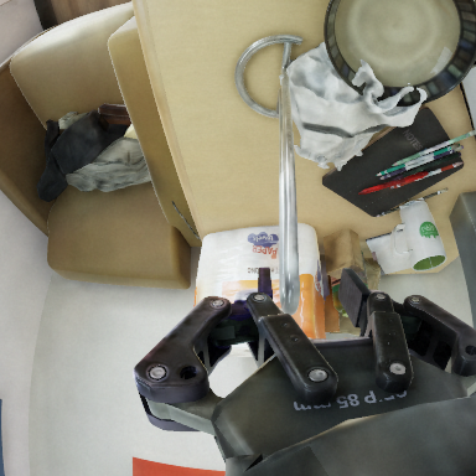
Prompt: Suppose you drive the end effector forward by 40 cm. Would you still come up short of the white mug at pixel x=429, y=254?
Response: No.

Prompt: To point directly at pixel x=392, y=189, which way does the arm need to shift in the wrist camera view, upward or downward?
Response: up

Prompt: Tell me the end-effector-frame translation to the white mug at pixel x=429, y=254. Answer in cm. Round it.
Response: right by 31, down by 10, forward by 29

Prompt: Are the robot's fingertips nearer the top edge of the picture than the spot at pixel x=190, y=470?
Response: Yes.

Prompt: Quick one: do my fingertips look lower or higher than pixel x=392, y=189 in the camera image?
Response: Lower.

